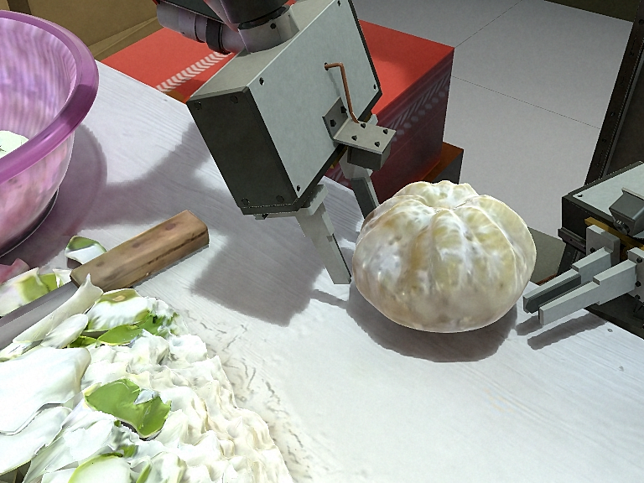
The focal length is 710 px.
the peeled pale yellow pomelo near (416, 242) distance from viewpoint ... 0.462 meters
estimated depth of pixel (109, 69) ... 0.811 meters
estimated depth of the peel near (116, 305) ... 0.493 meters
